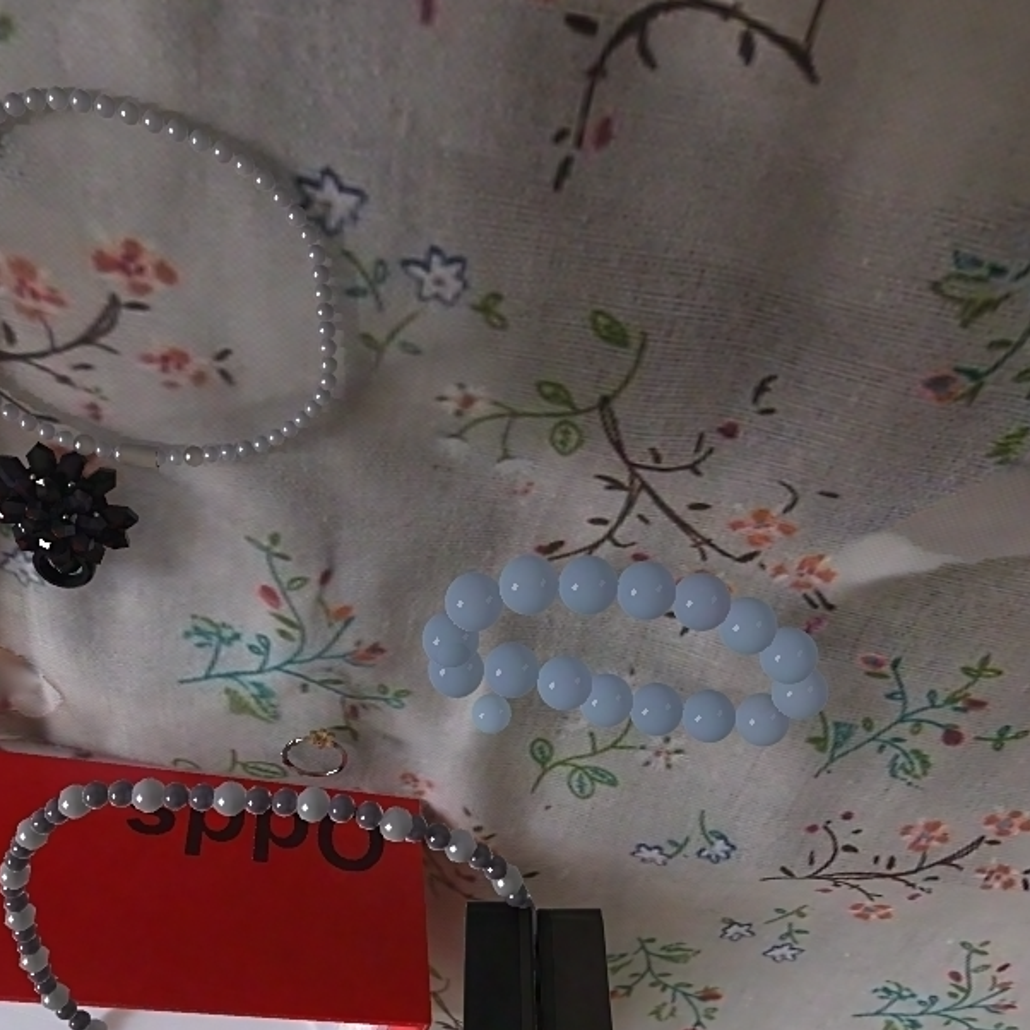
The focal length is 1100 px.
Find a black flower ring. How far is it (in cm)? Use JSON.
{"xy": [41, 497], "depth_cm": 18.6}
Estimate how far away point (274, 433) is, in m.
0.180
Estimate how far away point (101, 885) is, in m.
0.225
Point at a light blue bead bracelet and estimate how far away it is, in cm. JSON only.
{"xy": [702, 599], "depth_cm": 20.2}
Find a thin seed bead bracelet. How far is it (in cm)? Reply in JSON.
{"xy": [59, 810], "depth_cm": 10.1}
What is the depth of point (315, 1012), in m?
0.218
